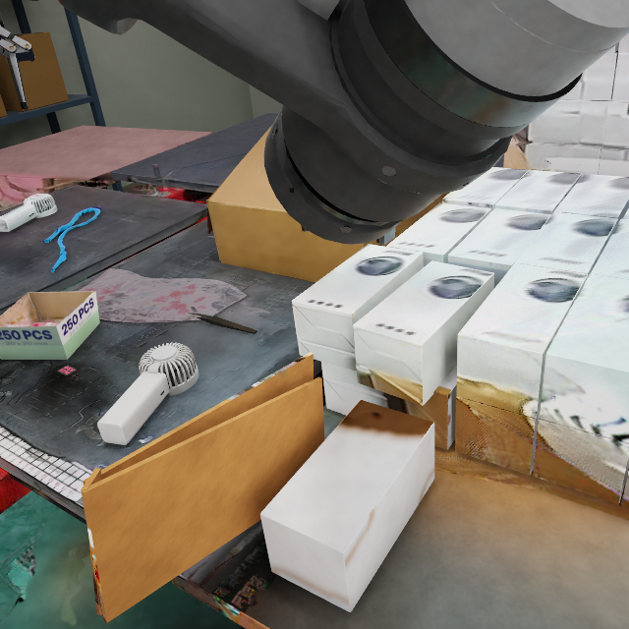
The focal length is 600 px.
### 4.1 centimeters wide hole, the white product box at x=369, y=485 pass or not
No.

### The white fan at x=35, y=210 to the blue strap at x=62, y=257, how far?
About 28.0 centimeters.

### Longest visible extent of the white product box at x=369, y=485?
About 15.3 centimeters.

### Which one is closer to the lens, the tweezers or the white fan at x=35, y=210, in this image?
The tweezers.

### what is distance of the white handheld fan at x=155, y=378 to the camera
About 62.6 centimeters.

